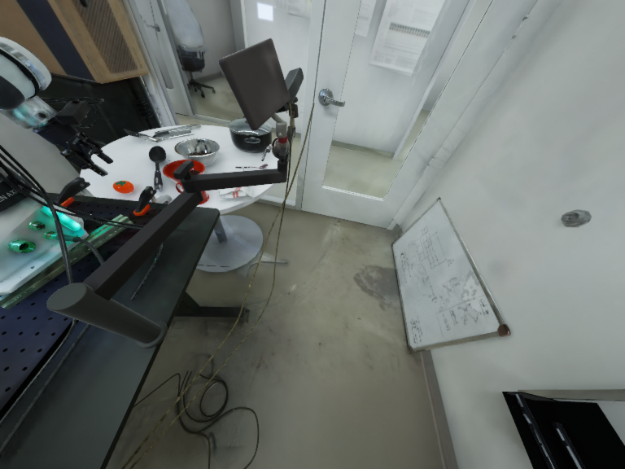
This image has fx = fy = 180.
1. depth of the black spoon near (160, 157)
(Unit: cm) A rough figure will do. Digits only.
92
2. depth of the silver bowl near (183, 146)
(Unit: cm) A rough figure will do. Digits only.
93
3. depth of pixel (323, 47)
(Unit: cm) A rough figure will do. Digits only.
99
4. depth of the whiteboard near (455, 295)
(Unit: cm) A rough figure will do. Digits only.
97
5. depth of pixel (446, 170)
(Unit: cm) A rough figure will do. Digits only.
129
